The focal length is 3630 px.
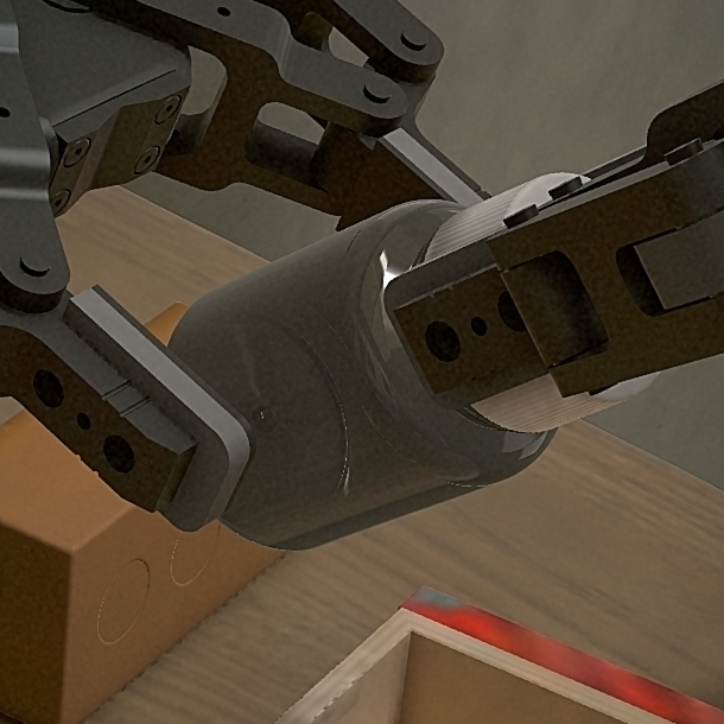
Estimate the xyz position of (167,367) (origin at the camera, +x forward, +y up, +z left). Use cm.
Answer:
(56.8, -0.1, 3.0)

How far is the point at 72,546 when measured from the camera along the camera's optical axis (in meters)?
0.747

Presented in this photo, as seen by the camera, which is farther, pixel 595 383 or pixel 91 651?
pixel 91 651

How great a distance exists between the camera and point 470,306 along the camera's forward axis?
0.526 meters

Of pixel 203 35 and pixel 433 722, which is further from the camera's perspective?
pixel 433 722

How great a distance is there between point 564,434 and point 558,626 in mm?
82

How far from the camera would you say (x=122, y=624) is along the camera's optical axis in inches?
30.65

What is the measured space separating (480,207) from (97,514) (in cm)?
22.2

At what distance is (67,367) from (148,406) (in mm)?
14

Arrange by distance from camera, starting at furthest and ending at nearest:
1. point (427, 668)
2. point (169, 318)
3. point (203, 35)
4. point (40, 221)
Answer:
point (169, 318)
point (427, 668)
point (203, 35)
point (40, 221)

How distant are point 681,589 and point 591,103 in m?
0.926

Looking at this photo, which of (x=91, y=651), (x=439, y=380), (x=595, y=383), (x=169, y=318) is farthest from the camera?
(x=169, y=318)

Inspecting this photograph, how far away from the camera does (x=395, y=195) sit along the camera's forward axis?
2.062ft

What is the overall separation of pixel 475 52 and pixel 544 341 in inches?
45.93

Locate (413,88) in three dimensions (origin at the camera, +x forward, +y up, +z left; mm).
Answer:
(647, 49, -9)

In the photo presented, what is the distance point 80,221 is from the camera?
965 mm

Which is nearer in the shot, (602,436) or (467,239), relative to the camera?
(467,239)

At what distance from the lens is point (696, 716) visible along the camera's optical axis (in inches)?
25.68

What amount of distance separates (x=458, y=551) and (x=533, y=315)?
35.9 cm

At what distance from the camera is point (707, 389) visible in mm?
1976

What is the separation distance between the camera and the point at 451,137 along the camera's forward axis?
5.467ft

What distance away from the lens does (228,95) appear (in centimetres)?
63.1

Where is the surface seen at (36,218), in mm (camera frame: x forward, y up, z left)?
(581, 23, 52)
